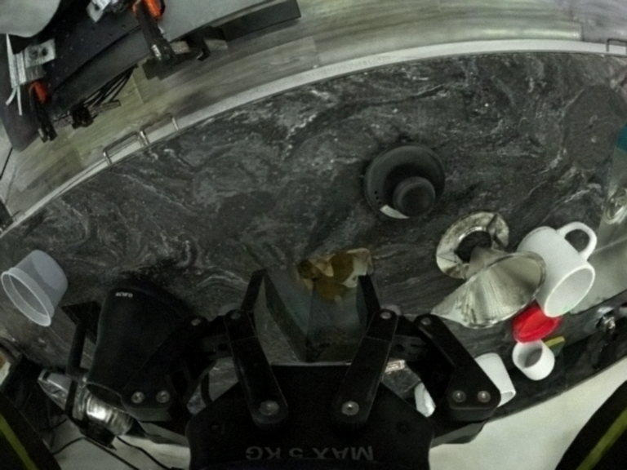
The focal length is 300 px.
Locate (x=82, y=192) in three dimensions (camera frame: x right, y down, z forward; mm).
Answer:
(-286, -53, 289)

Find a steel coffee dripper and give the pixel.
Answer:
(492, 277)

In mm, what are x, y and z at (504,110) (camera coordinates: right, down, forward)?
(188, -122, 231)

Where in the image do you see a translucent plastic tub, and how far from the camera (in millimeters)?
[38, 288], 304 millimeters

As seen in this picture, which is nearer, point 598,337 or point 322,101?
point 322,101

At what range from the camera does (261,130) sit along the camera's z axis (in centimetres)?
25.5

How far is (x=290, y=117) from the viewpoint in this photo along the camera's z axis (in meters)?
0.248

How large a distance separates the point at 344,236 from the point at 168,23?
358 mm

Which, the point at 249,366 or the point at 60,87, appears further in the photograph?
the point at 60,87

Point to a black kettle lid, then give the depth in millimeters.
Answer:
(405, 176), 257 millimeters

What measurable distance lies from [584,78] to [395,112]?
0.777 feet

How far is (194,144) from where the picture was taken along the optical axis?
0.860 feet

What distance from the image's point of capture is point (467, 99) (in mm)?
230

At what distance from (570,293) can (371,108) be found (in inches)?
13.07

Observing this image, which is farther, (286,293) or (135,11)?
(286,293)

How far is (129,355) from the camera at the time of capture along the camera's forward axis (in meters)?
0.294

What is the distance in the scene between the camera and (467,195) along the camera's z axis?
28.5 cm

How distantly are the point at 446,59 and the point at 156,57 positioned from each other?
31.9 cm

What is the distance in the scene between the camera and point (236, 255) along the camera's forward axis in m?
0.336

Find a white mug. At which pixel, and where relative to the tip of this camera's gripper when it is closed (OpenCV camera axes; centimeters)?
(556, 291), offset (31.6, 4.2, 10.8)

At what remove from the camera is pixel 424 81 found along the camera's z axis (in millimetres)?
225
